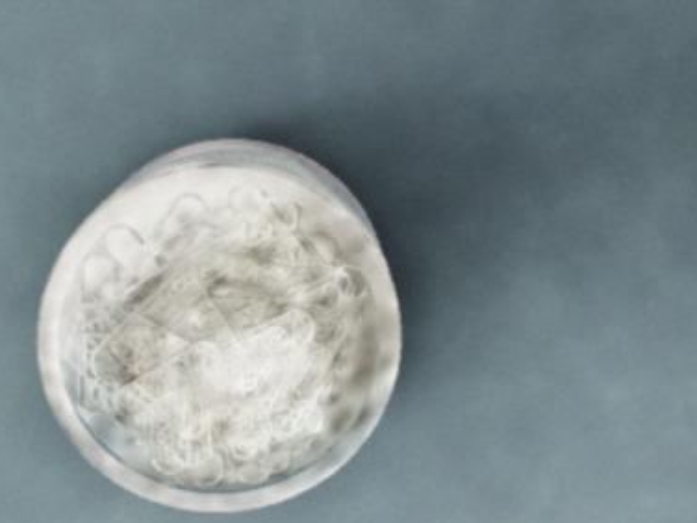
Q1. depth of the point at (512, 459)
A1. 25.6 cm

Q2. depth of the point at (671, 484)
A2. 25.9 cm

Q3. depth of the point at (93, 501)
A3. 25.5 cm

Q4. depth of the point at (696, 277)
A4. 24.8 cm

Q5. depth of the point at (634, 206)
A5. 24.5 cm

